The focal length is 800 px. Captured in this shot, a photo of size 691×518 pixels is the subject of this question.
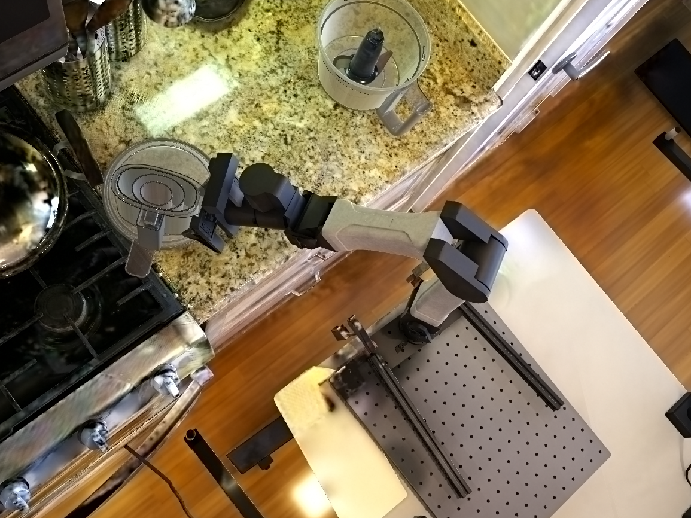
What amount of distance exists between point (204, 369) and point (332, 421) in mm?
245

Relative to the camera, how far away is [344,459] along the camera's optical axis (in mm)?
1390

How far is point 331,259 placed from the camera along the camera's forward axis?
2182mm

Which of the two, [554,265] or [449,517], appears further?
[554,265]

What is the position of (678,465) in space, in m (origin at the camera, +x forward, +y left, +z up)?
(1.526, -0.633, -0.393)

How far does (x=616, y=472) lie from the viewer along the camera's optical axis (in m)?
1.495

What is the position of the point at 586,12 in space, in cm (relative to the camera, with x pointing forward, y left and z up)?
(149.1, -44.8, 45.9)

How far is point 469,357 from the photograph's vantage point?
1.481 metres

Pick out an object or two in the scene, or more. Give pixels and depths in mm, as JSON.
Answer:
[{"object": "pale yellow slab", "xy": [343, 442], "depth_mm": 1398}, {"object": "food processor blade", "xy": [355, 63], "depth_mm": 1506}]

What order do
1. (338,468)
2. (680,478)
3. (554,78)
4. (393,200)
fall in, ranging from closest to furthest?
(338,468), (680,478), (393,200), (554,78)

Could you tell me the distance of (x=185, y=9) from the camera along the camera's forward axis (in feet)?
4.208

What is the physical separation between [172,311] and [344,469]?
0.402 meters

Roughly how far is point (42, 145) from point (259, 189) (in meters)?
0.405

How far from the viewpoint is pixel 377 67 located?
1550mm

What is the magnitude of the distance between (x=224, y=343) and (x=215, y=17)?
0.891 m

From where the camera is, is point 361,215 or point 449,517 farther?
point 449,517

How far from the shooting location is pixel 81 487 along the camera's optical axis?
1920 millimetres

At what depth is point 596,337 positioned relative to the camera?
61.61 inches
